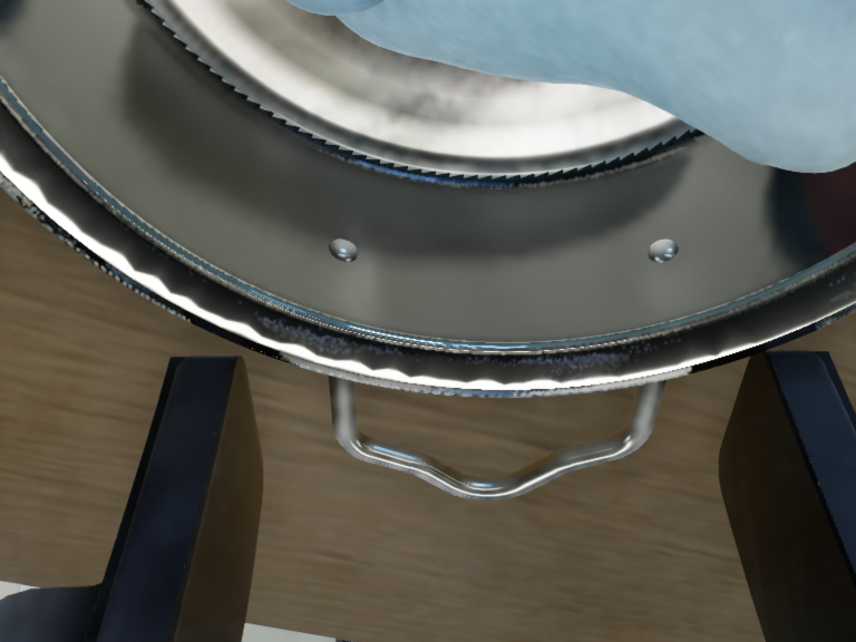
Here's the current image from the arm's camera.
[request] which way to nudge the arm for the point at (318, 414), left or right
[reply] From what I can see, left.
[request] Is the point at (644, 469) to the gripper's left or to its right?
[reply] right
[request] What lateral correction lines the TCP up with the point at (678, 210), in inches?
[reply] About 0.7 inches to the right, I think.
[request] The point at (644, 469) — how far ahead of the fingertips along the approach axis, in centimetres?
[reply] Approximately 2.0 centimetres.
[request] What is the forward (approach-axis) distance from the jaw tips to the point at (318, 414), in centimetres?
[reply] 2.0 centimetres along the approach axis.
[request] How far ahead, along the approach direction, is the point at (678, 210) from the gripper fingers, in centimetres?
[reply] Around 0.6 centimetres to go.
